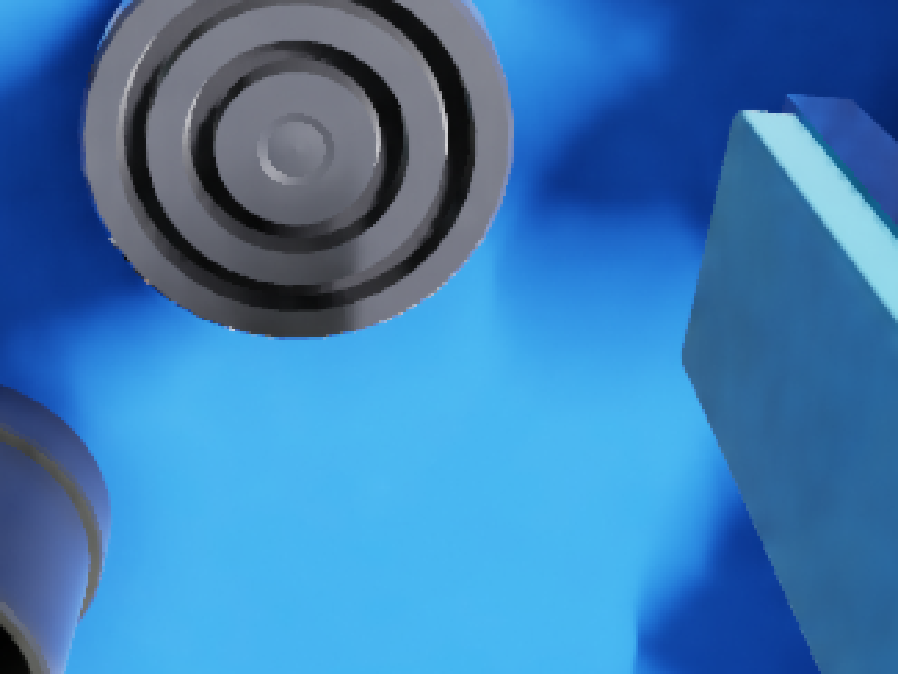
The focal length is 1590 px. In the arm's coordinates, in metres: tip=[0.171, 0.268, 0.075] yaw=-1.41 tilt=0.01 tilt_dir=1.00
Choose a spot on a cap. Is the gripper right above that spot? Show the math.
Cap: pixel (250, 53)
Spot straight below the gripper: (312, 38)
Gap right in the picture ≈ -0.004 m
Gap up in the picture ≈ -0.002 m
Picture right, in the arm's axes = (cos(yaw), sin(yaw)) = (cos(-1.41), sin(-1.41)) = (0.160, -0.987)
Picture up, in the arm's axes = (-sin(yaw), cos(yaw)) = (0.987, 0.160)
Move = gap right · picture right + gap up · picture up = -0.004 · (0.160, -0.987) + (-0.002) · (0.987, 0.160) = (-0.003, 0.004) m
Target = tip + move = (0.171, 0.268) + (-0.003, 0.004) = (0.168, 0.272) m
Length of the move = √((-0.003)² + 0.004²) = 0.005 m
Lined up (within 0.02 m)? 0.005 < 0.02, so yes
